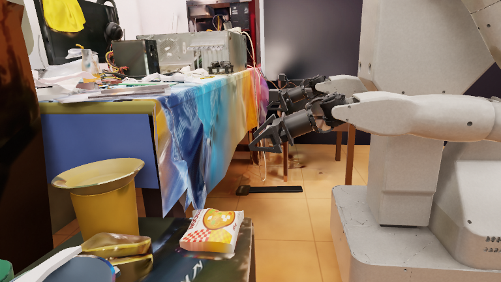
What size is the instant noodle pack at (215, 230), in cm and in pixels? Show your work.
Physical size ≈ 10.7 cm
Edges: (187, 228), (238, 232)
Size in the image = sqrt((238 - 187)^2 + (232 - 228)^2) = 51 px
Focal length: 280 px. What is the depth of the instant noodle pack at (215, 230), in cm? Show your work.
Distance = focal length * physical size / size in the image = 280 * 10.7 / 51 = 58.7 cm
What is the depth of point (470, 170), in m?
0.839
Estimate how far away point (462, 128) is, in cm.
59.5
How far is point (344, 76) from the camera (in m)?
1.093
